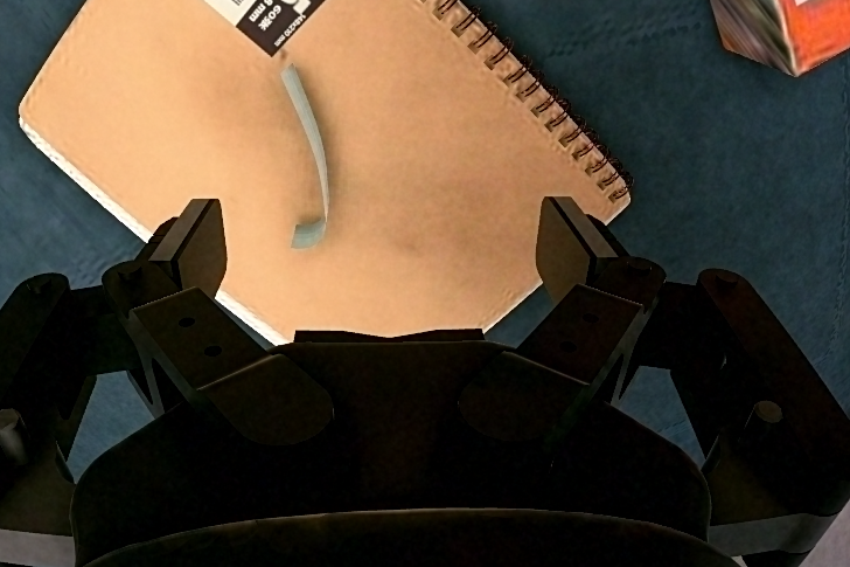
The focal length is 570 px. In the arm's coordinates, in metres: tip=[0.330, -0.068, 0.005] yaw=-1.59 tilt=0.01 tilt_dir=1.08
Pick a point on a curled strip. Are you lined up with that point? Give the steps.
Curled strip: at (293, 85)
Where the gripper would land: (379, 154)
Gap right in the image ≈ -0.030 m
Gap up in the image ≈ 0.027 m
Image right, in the arm's axes = (cos(yaw), sin(yaw)) = (cos(-1.59), sin(-1.59)) = (-0.019, -1.000)
Image up, in the arm's axes = (-sin(yaw), cos(yaw)) = (1.000, -0.019)
Move = gap right × image right + gap up × image up = -0.030 × (-0.019, -1.000) + 0.027 × (1.000, -0.019) = (0.028, 0.029) m
Target = tip + move = (0.330, -0.068) + (0.028, 0.029) = (0.358, -0.039) m
Length of the move = √(0.028² + 0.029²) = 0.040 m
Lined up (within 0.02 m)? 0.040 ≥ 0.02, so no
